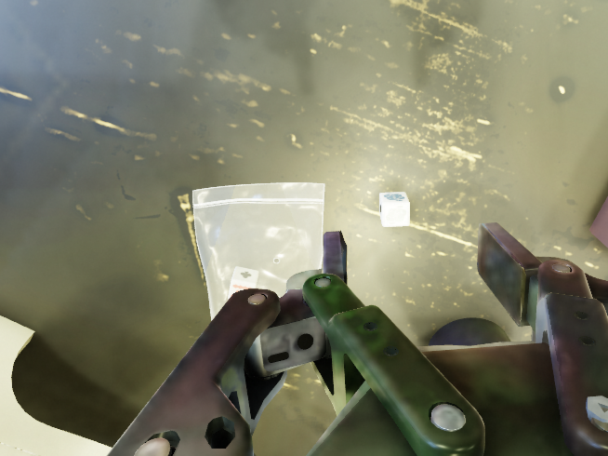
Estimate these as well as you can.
**Relative to the gripper, how far over to the left or right is the surface at column 40, row 4? Tell me briefly.**
Estimate: 177 millimetres left.

**Would the jaws have to travel up or down in the wrist-cam image to be aimed directly at the surface at column 40, row 4? Tell me briefly.**
Up.

**which way to nudge the arm for the surface at column 338, row 180, left or right
Answer in a sentence.**
For the surface at column 338, row 180, it's left.

**What's the camera depth reading for the surface at column 338, row 180? Answer in a sentence.**
The surface at column 338, row 180 sits about 256 millimetres away.

